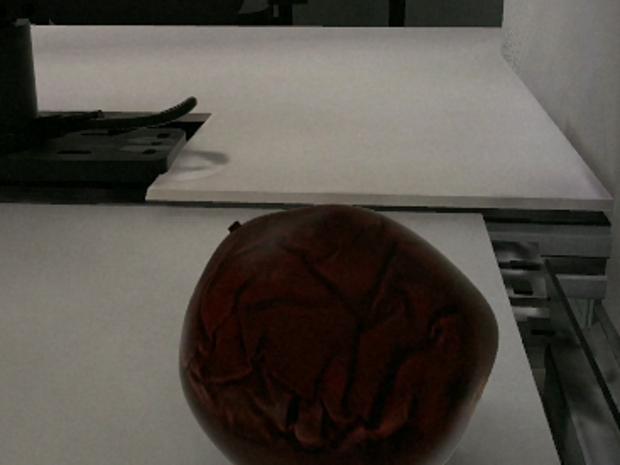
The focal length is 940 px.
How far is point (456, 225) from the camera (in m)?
0.398
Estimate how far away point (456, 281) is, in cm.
20.6
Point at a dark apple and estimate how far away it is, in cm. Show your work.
Position in the image: (276, 359)
Edges: (181, 333), (498, 333)
Size in the image = 498 − 181 = 317 px
Real size ≈ 7.1 cm
Depth = focal length × real size ÷ size in the image = 940 × 7.1 ÷ 317 = 21.1 cm
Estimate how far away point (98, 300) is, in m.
0.336
